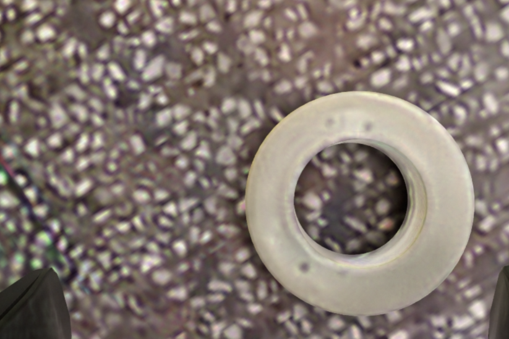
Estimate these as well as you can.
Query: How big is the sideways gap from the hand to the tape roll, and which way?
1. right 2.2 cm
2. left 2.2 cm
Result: 1
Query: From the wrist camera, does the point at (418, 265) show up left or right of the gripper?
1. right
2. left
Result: 1
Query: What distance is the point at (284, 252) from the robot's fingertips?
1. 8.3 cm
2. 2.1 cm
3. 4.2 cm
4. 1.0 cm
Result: 2
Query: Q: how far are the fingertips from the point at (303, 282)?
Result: 2.1 cm
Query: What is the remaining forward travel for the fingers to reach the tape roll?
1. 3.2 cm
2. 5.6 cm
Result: 1
